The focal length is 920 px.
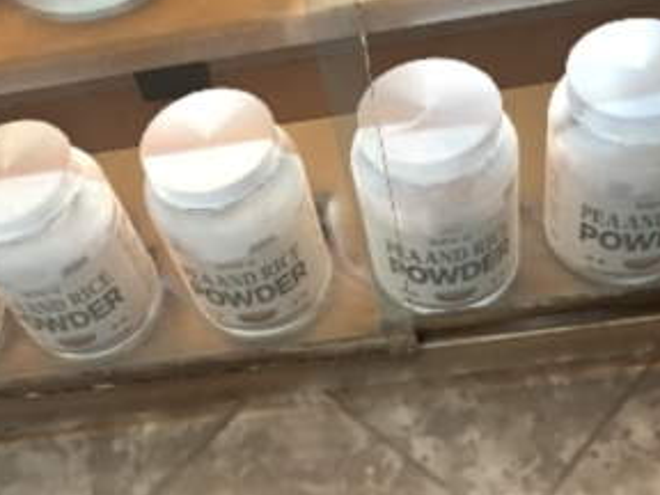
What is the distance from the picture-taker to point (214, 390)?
3.280 ft

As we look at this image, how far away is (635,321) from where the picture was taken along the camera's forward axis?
0.926 metres

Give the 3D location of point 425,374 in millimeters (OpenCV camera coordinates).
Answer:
(102, 138, 994)

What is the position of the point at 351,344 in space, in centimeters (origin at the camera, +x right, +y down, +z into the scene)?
(2.2, 10.0, 93.5)

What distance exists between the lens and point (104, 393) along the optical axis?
0.991 m

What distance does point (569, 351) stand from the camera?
0.969 m

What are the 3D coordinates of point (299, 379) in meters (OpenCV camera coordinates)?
(-0.033, 0.142, 0.988)

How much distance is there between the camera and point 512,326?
94.3 centimetres

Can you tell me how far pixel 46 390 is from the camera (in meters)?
0.982

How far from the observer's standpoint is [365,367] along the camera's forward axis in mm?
975

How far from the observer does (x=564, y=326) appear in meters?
0.933

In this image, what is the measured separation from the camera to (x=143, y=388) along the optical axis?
0.987 metres
